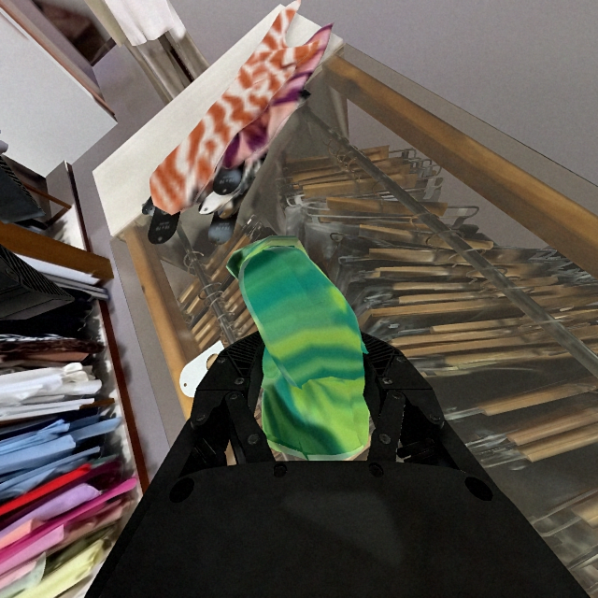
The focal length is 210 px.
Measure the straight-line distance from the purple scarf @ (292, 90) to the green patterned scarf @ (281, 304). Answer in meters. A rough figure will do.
0.45 m

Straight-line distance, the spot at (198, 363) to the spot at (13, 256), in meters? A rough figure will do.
0.23 m

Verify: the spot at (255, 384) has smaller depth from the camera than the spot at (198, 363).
yes

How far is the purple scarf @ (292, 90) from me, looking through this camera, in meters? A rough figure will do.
0.37 m

